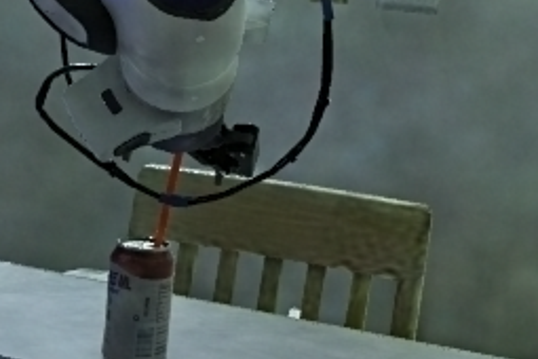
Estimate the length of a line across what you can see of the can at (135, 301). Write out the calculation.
Physical span ~ 6.3 cm
Edge pixels: (107, 299), (170, 304)
Span in the image = sqrt((170 - 107)**2 + (304 - 299)**2) = 63 px
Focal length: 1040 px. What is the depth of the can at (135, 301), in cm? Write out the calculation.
Distance = focal length * physical span / span in the image = 1040 * 6.3 / 63 = 104.0 cm
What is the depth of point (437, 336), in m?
2.054
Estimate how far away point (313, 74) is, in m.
2.119
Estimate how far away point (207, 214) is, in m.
1.435
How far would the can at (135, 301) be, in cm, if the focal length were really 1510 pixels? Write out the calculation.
Distance = focal length * physical span / span in the image = 1510 * 6.3 / 63 = 151.0 cm
